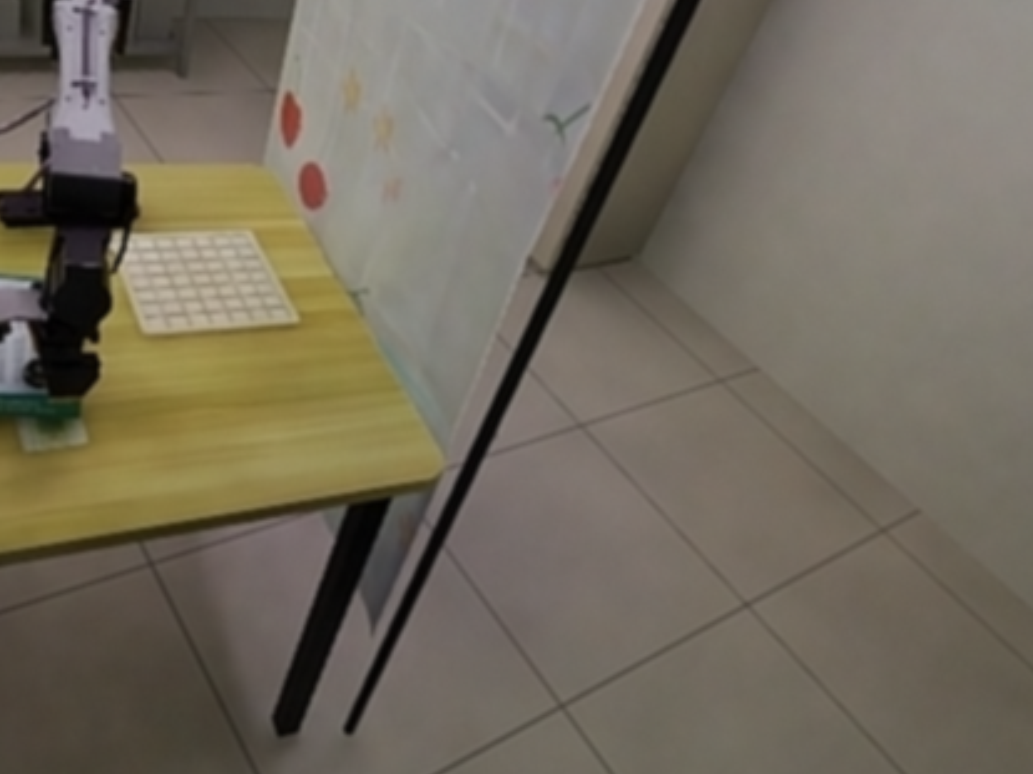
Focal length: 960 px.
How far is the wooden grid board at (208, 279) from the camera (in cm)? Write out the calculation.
Real size ≈ 22.3 cm
Edge pixels: (124, 286), (276, 274)
Size in the image = √((276 − 124)² + (286 − 274)²) = 152 px
Distance from the camera = focal length × real size / size in the image = 960 × 22.3 / 152 = 140.8 cm
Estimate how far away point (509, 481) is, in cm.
230.7
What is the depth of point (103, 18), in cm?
100.2
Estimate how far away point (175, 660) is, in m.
1.73
